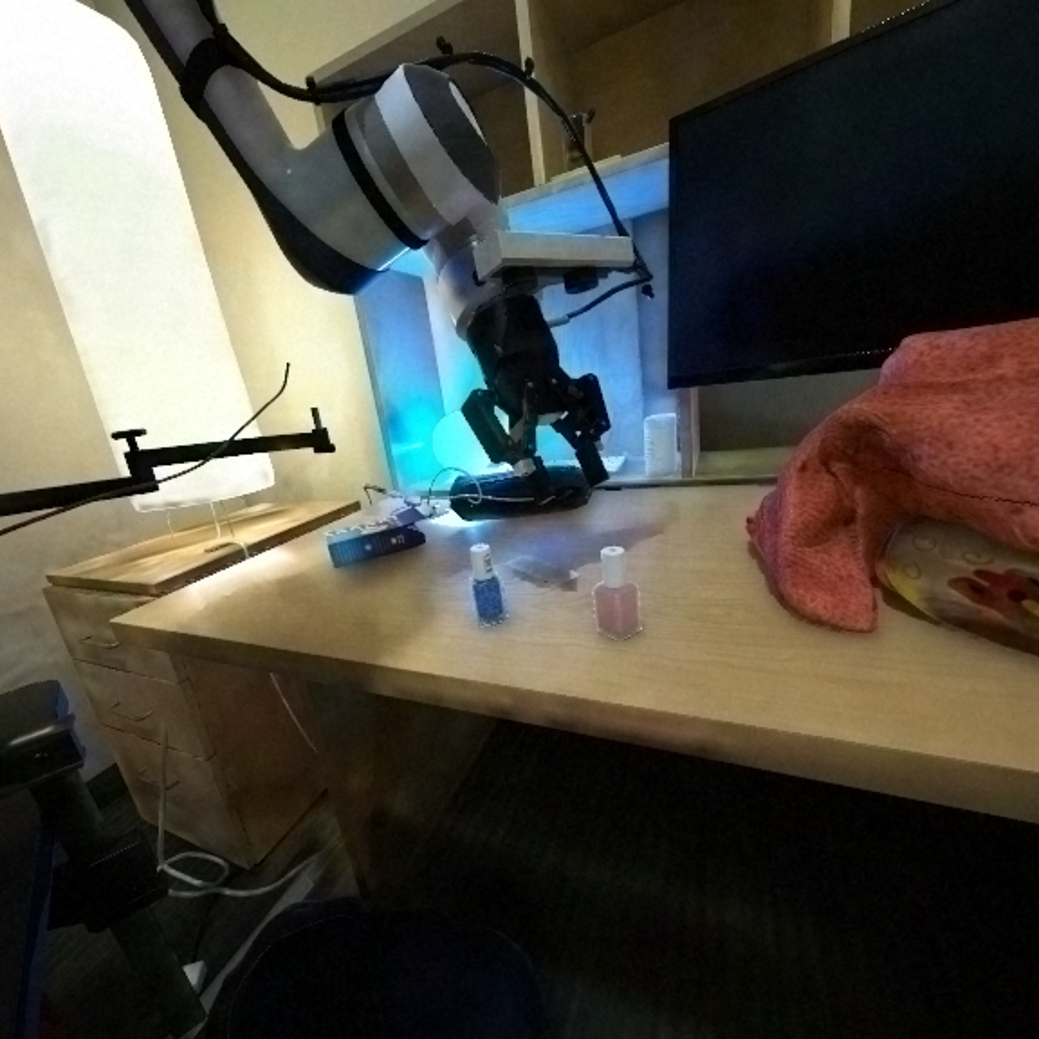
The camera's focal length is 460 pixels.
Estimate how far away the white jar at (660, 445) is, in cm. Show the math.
Actual size ≈ 10.2 cm
Endpoints: (660, 414), (660, 475)
Size in pixels = 475 - 414 = 61 px
Distance = focal length · actual size / size in pixels = 460 · 10.2 / 61 = 76.9 cm
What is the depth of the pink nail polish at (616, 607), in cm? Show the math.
Actual size ≈ 4.1 cm
Endpoints: (615, 588), (619, 640)
Size in pixels = √((619 - 615)² + (640 - 588)²) = 52 px
Distance = focal length · actual size / size in pixels = 460 · 4.1 / 52 = 36.3 cm
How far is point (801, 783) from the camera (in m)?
1.037
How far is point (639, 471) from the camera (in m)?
0.861
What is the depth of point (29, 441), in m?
1.128
